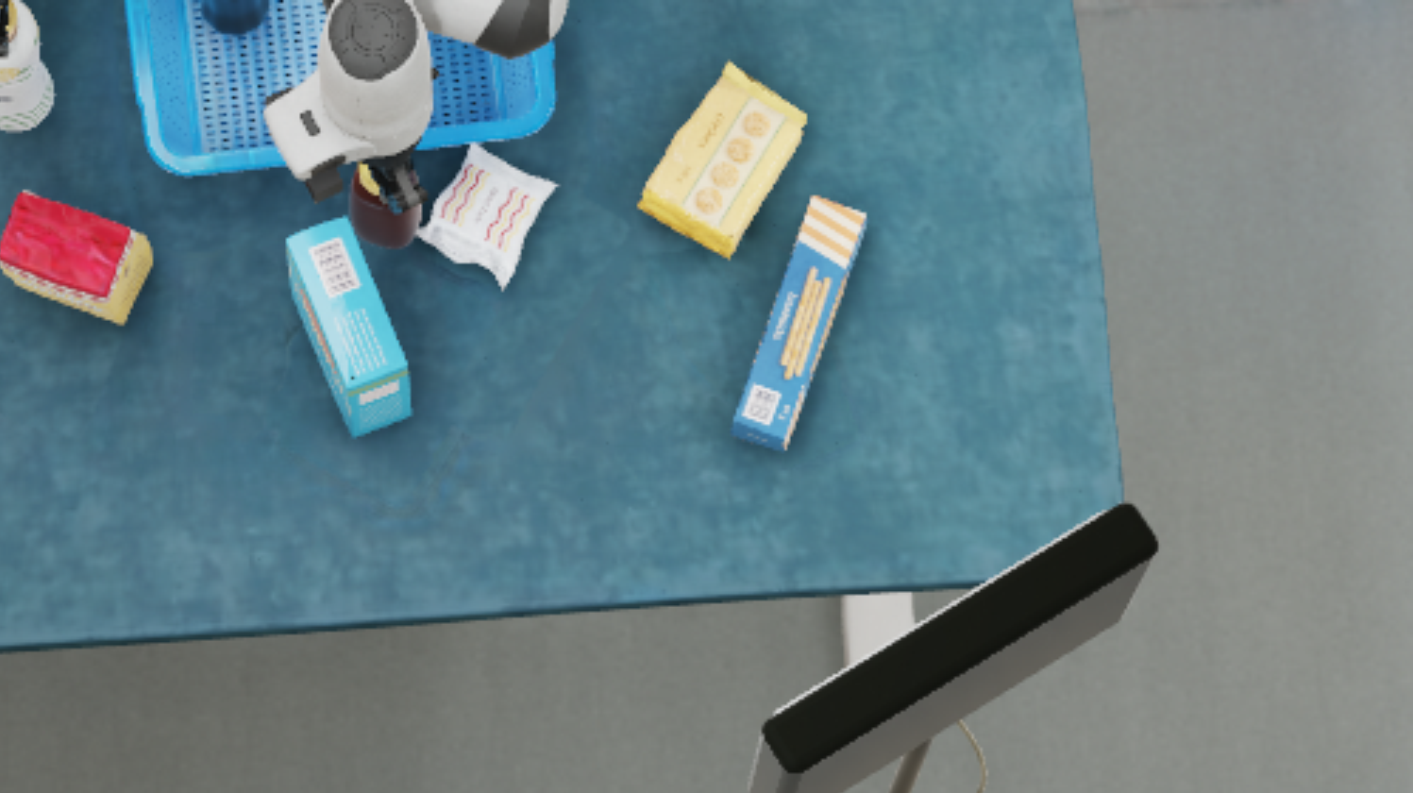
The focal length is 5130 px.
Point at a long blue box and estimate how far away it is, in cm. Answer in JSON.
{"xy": [814, 278], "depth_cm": 441.2}
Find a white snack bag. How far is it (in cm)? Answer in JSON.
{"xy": [488, 194], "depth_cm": 442.6}
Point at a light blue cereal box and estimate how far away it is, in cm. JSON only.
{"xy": [349, 352], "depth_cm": 425.3}
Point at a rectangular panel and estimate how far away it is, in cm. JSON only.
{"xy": [961, 641], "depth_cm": 320.5}
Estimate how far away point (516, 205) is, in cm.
442.8
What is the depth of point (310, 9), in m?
4.488
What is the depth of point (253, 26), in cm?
446.0
